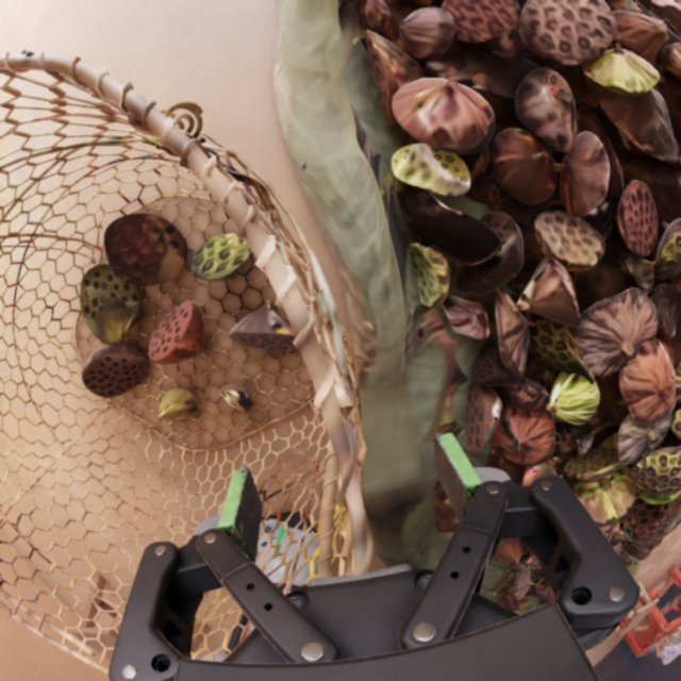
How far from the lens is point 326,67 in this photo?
299 mm

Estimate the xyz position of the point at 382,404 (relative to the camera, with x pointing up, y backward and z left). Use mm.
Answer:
(-95, -500, -62)

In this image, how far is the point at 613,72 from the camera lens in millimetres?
220

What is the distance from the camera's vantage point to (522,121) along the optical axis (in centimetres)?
31.0

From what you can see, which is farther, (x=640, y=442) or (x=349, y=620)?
(x=640, y=442)

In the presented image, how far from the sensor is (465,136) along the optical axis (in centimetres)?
30.7

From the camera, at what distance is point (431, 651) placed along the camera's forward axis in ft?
0.086

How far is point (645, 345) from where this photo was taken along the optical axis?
0.333 meters

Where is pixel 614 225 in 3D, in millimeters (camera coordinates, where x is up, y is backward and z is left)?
(167, -368, -397)

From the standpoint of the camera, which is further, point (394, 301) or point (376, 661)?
point (394, 301)

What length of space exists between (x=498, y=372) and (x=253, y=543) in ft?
1.216

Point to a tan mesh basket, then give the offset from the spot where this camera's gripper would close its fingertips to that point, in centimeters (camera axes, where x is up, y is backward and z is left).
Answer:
(195, 152), offset (10.3, 8.4, 3.8)

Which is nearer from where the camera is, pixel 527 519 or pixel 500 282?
pixel 527 519

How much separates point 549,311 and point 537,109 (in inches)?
9.71

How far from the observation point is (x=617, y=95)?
0.257 m

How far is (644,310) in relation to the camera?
32.7cm

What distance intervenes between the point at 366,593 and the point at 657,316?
1.610ft

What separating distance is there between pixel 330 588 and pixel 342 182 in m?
0.348
